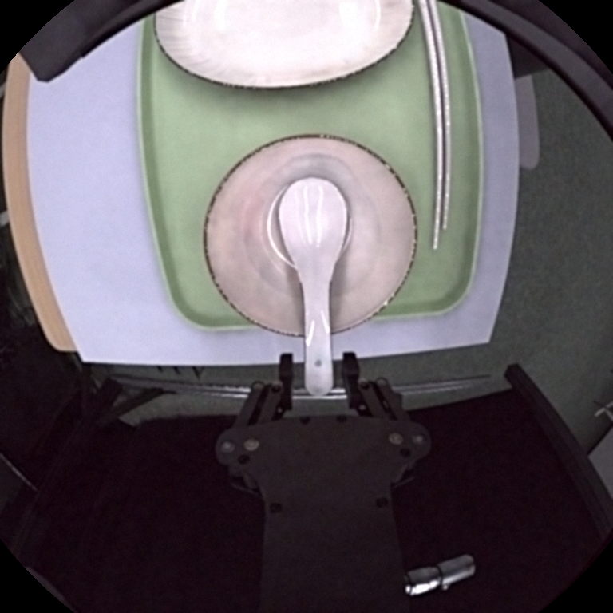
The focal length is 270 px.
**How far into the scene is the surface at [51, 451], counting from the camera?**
approx. 715 mm

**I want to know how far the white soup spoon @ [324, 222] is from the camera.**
approx. 174 mm

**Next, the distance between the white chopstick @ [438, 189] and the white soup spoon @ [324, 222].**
approx. 95 mm

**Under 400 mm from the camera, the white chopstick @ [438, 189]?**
yes

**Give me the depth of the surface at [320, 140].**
approx. 109 mm

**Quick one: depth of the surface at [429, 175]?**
approx. 172 mm

